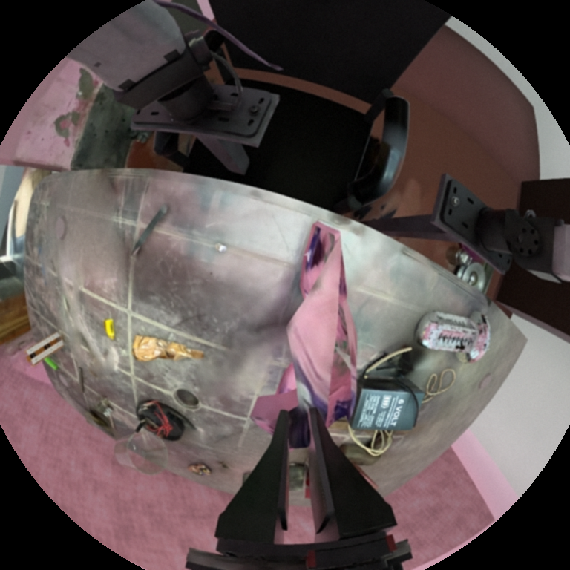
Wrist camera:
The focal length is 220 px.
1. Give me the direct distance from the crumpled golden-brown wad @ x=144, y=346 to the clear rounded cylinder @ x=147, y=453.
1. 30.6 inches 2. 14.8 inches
2. 14.8 inches
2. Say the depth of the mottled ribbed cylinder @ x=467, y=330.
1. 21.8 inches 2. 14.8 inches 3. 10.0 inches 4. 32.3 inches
3. 10.0 inches
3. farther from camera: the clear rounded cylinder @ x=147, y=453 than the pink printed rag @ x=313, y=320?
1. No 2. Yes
2. Yes
